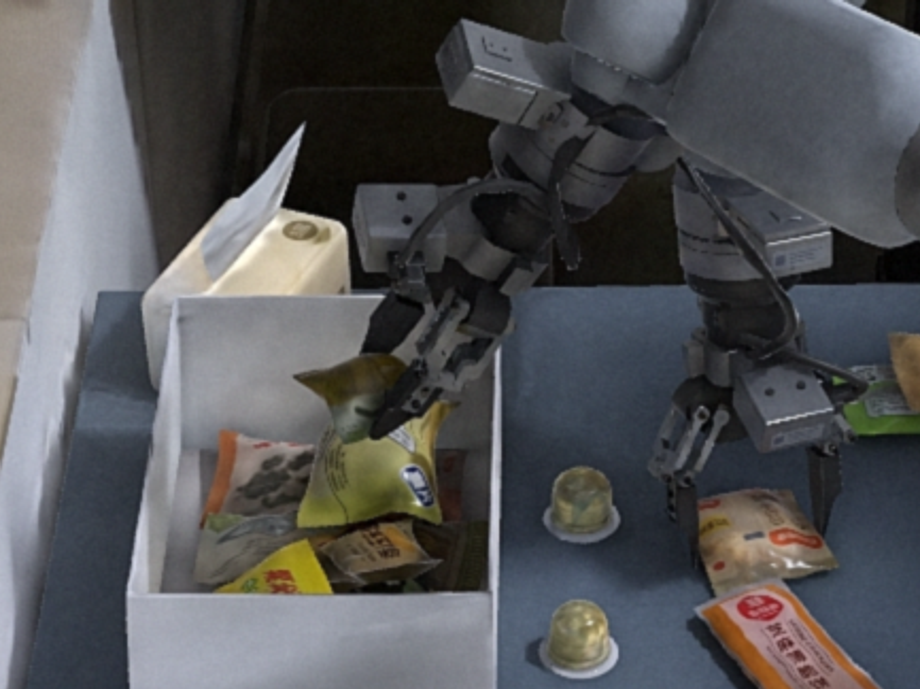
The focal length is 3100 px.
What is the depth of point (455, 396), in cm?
199.3
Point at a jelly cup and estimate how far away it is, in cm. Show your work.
Pixel: (595, 515)
Edges: (582, 467), (582, 542)
Span in pixels = 542 - 467 = 75 px
True span ≈ 4.7 cm
Depth = focal length × true span / span in pixels = 3100 × 4.7 / 75 = 194.3 cm
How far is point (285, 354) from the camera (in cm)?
197.5
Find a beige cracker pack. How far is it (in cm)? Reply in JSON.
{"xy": [791, 545], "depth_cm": 192.1}
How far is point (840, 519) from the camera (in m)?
1.96
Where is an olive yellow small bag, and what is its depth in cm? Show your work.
Pixel: (351, 413)
Edges: (347, 359), (369, 435)
Span in pixels = √((369 - 347)² + (435 - 359)²) = 79 px
True span ≈ 4.6 cm
Depth = focal length × true span / span in pixels = 3100 × 4.6 / 79 = 180.5 cm
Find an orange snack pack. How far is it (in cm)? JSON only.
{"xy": [789, 636], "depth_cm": 185.5}
